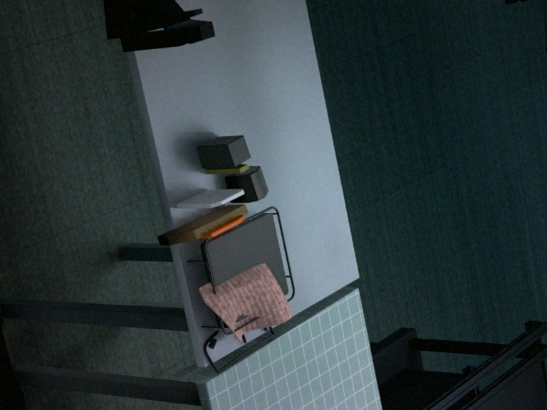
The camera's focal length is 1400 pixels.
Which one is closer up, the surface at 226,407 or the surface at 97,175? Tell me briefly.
The surface at 226,407 sits closer.
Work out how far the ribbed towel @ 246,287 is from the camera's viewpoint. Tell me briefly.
It's about 3.07 m away.
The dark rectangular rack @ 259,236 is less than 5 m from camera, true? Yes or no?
yes
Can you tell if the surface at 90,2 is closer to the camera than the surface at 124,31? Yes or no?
no
